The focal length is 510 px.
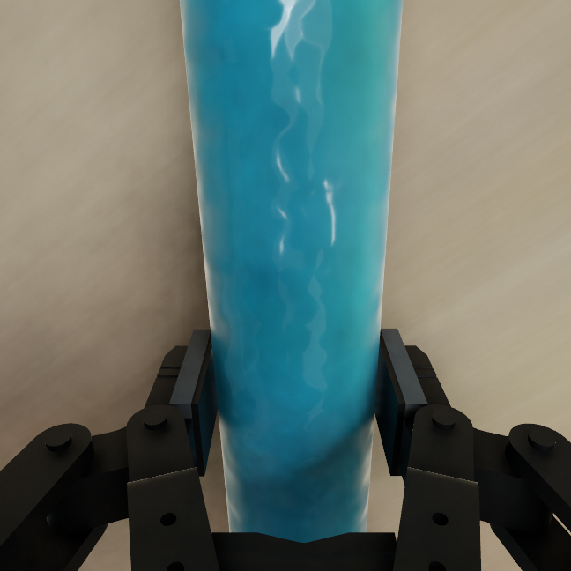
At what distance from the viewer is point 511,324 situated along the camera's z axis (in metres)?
0.185

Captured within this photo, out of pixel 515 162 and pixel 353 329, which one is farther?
pixel 515 162

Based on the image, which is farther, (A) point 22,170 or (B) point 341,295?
(A) point 22,170

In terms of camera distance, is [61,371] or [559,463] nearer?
[559,463]

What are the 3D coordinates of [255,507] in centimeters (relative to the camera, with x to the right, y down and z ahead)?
(-0.8, 6.1, 14.1)

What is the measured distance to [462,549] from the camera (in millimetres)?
76

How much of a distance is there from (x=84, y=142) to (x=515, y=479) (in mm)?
147

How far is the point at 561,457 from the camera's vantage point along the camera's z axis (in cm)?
10.0

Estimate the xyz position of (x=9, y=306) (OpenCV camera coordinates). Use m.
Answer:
(-0.099, 0.007, 0.183)

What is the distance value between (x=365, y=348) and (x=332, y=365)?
1.0cm

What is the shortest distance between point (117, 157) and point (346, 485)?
119 millimetres

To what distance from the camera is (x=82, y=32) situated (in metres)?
0.145

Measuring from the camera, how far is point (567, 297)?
0.180 metres

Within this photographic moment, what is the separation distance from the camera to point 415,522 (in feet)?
0.264

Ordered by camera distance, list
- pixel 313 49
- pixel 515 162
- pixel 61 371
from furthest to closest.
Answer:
pixel 61 371 > pixel 515 162 > pixel 313 49

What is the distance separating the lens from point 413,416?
11.8cm

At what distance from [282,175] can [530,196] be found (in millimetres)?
103

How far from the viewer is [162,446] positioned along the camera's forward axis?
0.103m

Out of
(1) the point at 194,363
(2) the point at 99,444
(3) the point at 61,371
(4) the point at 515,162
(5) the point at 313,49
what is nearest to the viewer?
(5) the point at 313,49

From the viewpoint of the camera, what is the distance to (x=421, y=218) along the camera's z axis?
0.168m

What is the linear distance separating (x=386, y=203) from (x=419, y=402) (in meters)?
0.046

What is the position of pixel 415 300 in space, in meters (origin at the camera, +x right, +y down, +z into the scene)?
(0.046, 0.005, 0.181)
